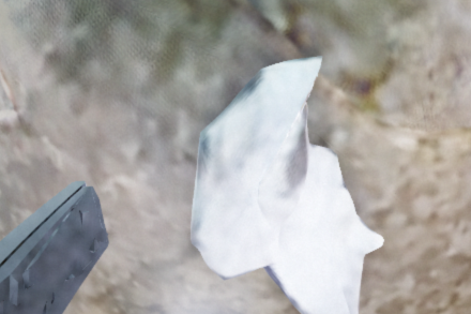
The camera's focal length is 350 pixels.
<question>For this frame, decide whether the end effector is aligned with the crumpled white paper @ (252, 196) to within 1cm.</question>
<answer>no</answer>
<question>How big is the gap between the gripper tips and the spot at pixel (59, 27)? A rough figure will do. Tell me briefly.</question>
<answer>The spot at pixel (59, 27) is 13cm away.</answer>
<question>Along the gripper's pointing direction, would the crumpled white paper @ (252, 196) lie beyond a 7.2cm advance?</question>
<answer>no</answer>
